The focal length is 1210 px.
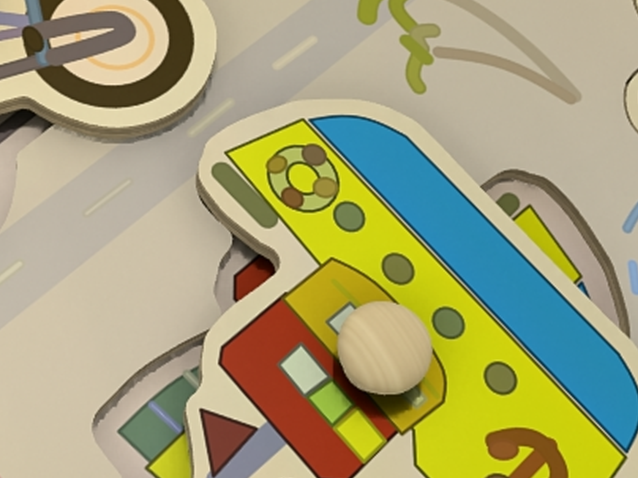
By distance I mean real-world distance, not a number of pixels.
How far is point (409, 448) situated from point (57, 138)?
0.067 m

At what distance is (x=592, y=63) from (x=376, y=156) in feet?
0.146

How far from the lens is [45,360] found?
16.2 cm

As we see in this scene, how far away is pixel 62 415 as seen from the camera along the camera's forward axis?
0.159 meters

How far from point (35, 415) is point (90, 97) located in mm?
47

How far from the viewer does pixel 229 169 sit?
6.90 inches

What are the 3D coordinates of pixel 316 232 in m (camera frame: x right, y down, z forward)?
(0.000, -0.001, 0.174)

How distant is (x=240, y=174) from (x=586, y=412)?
0.059m

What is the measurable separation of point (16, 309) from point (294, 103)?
0.052 metres

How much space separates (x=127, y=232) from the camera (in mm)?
172

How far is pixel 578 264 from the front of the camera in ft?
0.621

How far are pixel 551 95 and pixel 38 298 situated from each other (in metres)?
0.088

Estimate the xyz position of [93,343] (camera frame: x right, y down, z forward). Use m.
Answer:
(-0.031, 0.014, 0.164)

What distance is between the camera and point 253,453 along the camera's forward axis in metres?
0.159

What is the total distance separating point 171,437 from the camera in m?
0.165

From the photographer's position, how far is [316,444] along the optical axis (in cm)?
16.2

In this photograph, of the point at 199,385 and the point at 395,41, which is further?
the point at 395,41

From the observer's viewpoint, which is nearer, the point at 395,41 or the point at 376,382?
the point at 376,382

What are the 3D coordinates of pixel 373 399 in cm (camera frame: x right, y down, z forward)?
(0.7, 2.2, 16.6)

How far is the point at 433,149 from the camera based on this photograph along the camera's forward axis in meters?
0.184
